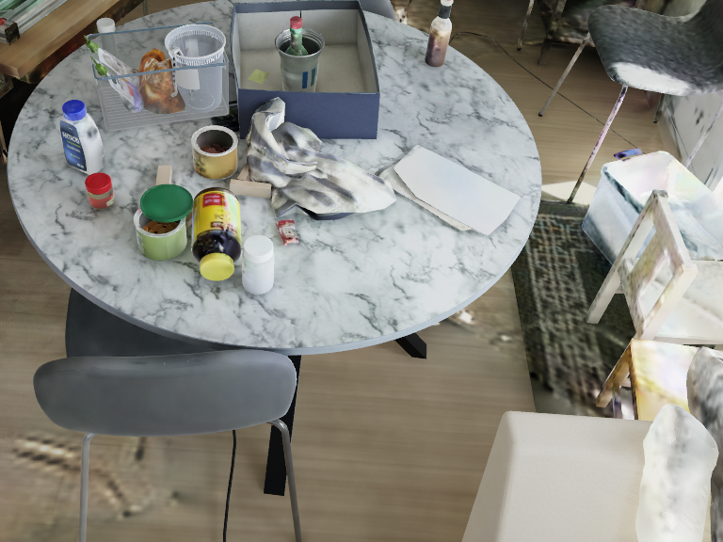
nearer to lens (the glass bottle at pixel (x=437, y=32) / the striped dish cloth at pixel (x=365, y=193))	the striped dish cloth
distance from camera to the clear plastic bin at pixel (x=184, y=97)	1.50 m
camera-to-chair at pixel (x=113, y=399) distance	1.17 m
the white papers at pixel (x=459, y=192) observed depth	1.47 m
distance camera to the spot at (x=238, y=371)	1.15 m
